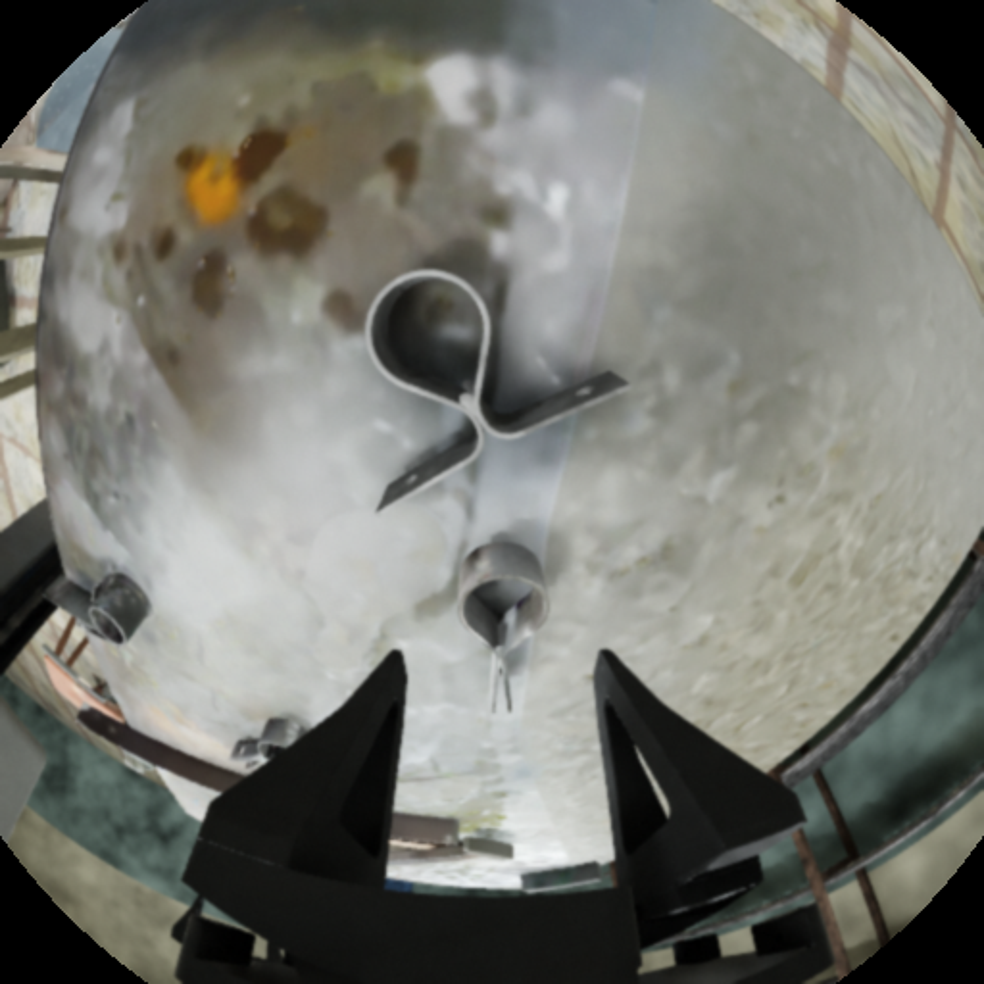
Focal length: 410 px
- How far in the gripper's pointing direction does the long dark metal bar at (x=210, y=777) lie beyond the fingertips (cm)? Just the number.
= 4.2
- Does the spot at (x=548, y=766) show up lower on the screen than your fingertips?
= yes
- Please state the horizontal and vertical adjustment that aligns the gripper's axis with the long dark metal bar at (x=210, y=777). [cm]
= left by 30.0, down by 29.8
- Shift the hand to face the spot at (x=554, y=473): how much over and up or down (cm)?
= right by 2.2, up by 3.5
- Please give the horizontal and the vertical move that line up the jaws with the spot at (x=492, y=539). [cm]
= left by 0.2, up by 0.5
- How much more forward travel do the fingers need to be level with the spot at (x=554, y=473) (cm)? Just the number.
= 6.5
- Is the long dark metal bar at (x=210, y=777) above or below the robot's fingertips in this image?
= below
